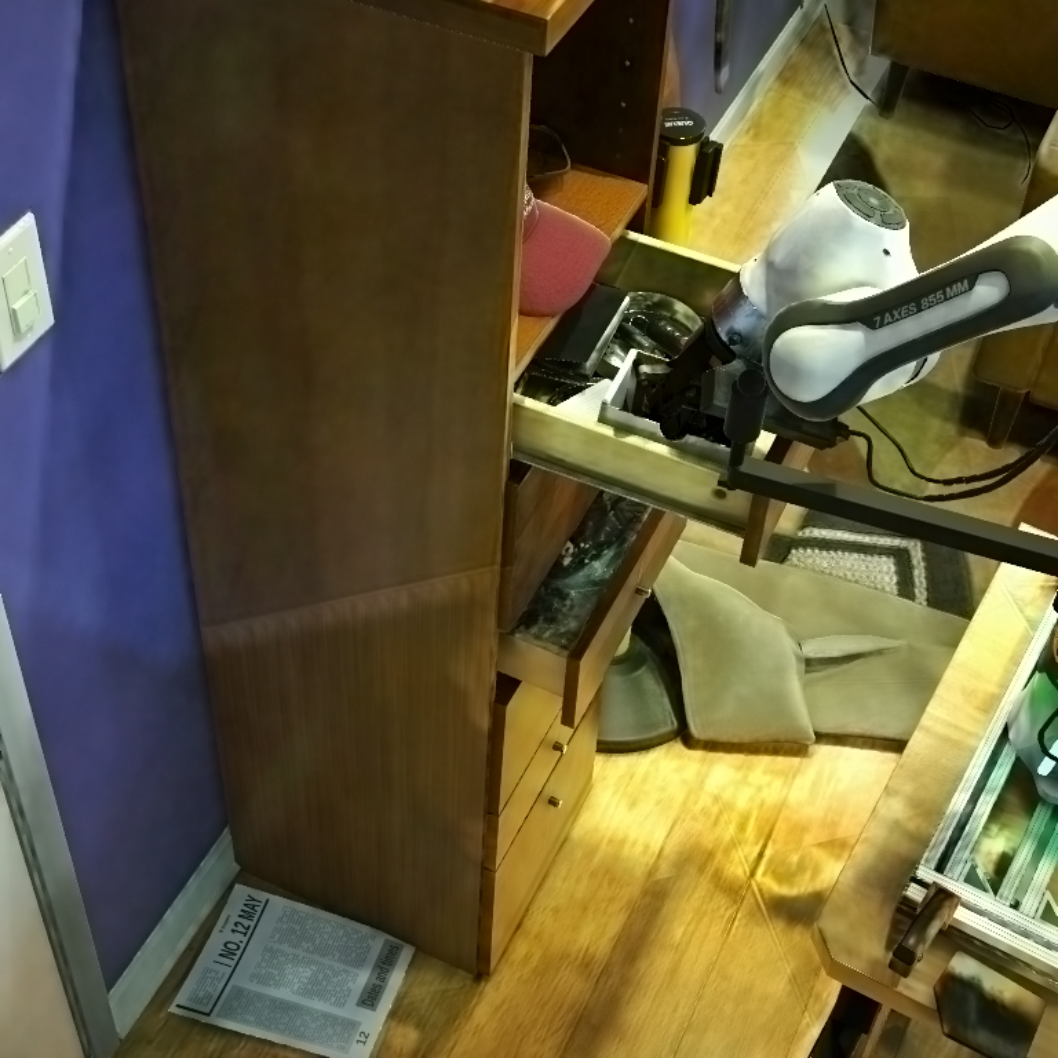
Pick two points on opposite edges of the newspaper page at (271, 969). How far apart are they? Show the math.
Actual size ≈ 27.3 cm
Endpoints: (204, 947), (389, 1009)
Size in pixels = √((389 − 204)² + (1009 − 947)²) = 195 px
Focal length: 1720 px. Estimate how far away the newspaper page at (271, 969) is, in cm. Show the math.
Distance from the camera = focal length × actual size ÷ size in pixels = 1720 × 27.3 ÷ 195 = 240.8 cm
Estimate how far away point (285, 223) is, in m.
1.575
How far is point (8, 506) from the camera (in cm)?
161.9
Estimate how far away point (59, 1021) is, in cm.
214.3
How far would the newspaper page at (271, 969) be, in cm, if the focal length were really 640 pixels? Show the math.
Distance from the camera = focal length × actual size ÷ size in pixels = 640 × 27.3 ÷ 195 = 89.6 cm
